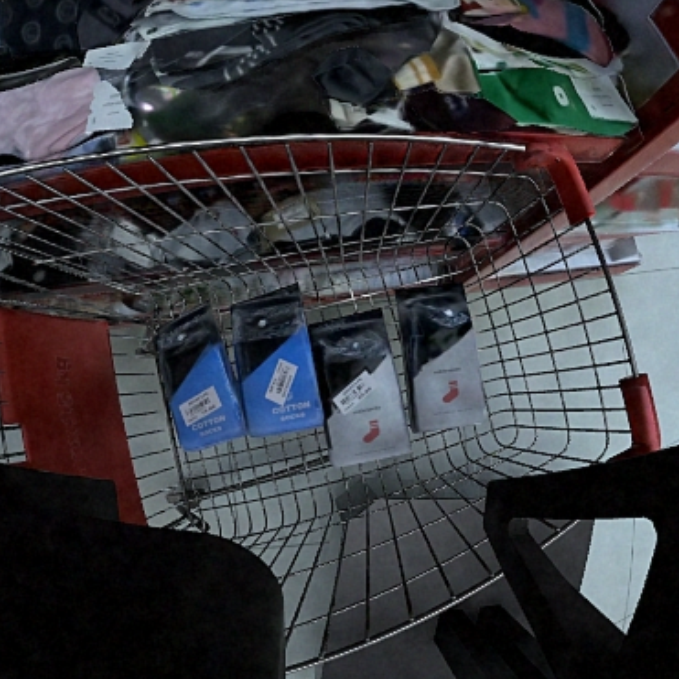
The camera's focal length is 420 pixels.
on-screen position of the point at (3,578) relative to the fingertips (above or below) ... Below
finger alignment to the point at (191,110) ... 81mm left and 207mm up
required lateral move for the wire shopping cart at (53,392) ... Left
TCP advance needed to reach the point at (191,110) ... 169mm
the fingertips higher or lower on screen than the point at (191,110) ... Lower
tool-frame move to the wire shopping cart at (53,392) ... 254mm left, 20mm down and 278mm forward
